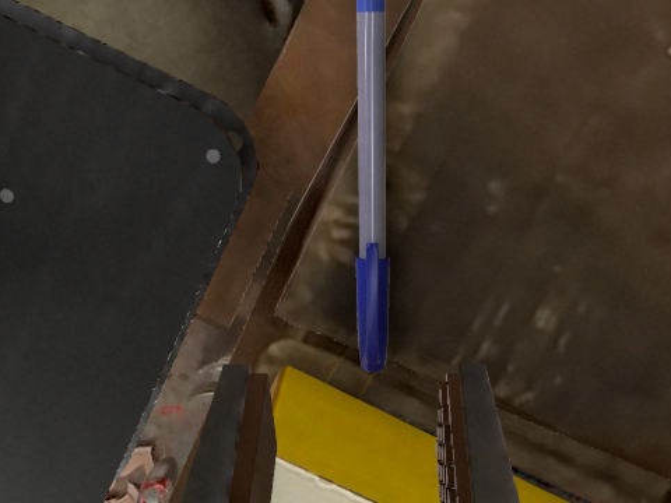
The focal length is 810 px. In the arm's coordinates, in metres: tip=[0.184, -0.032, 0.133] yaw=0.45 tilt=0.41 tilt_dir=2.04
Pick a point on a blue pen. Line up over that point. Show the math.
Blue pen: at (371, 116)
Going straight down, the gripper lands at: (367, 259)
Offset right in the image ≈ 0.002 m
Offset up in the image ≈ 0.040 m
Image right, in the arm's axes = (cos(yaw), sin(yaw)) = (cos(0.45), sin(0.45)) = (0.900, 0.435)
Image up, in the arm's axes = (-sin(yaw), cos(yaw)) = (-0.435, 0.900)
Move = offset right * image right + offset up * image up = 0.002 * (0.900, 0.435) + 0.040 * (-0.435, 0.900) = (-0.016, 0.037) m
New position = tip + move = (0.184, -0.032) + (-0.016, 0.037) = (0.168, 0.005) m
Length of the move = sqrt((-0.016)^2 + 0.037^2) = 0.040 m
Lined up before moving (within 0.02 m)? 0.040 >= 0.02, so no
